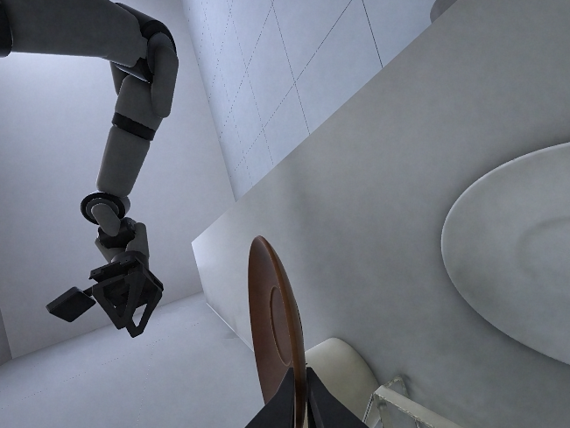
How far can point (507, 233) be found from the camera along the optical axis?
0.15 metres

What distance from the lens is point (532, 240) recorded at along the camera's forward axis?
13.9 cm

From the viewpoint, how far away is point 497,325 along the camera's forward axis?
0.15m

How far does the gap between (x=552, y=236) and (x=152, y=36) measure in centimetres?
50.3

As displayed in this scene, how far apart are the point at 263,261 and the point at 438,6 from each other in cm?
98.9

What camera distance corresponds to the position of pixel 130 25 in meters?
0.31

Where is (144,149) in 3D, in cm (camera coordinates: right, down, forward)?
(-26.3, -11.7, 41.3)

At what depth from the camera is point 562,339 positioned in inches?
5.05

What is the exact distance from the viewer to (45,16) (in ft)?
0.73

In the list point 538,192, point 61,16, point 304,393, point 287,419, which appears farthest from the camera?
point 61,16

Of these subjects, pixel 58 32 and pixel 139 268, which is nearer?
pixel 58 32

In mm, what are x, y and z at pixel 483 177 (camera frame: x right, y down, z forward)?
(140, -25, 147)

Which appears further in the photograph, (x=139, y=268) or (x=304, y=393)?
(x=139, y=268)

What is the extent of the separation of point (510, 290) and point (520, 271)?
0.62 inches

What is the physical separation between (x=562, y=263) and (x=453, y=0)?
91.5 centimetres

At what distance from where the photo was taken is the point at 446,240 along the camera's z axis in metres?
0.17

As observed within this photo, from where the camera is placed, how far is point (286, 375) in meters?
0.11

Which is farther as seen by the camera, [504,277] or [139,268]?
[139,268]

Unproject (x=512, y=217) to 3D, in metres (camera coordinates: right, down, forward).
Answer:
(0.160, 0.004, 0.144)

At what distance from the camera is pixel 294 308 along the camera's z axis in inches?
4.73

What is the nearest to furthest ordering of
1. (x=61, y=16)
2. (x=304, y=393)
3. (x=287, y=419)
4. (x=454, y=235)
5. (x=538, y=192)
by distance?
(x=287, y=419), (x=304, y=393), (x=538, y=192), (x=454, y=235), (x=61, y=16)

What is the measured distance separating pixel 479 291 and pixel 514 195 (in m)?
0.08

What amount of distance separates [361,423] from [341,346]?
309 millimetres
